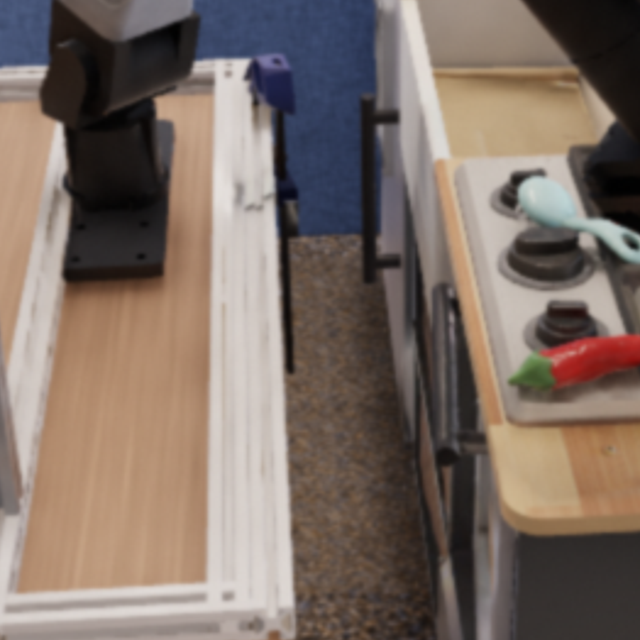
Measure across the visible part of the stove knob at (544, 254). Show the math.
Real size ≈ 4.6 cm
Edge pixels: (508, 254), (583, 254)
Size in pixels = 583 − 508 = 75 px
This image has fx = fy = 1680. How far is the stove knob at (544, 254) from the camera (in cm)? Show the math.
Distance = focal length × real size ÷ size in pixels = 1680 × 4.6 ÷ 75 = 103.0 cm
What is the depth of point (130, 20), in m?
0.990
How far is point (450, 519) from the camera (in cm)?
132.6
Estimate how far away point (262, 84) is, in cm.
118.6
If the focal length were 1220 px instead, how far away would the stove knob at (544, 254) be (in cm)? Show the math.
Distance = focal length × real size ÷ size in pixels = 1220 × 4.6 ÷ 75 = 74.8 cm
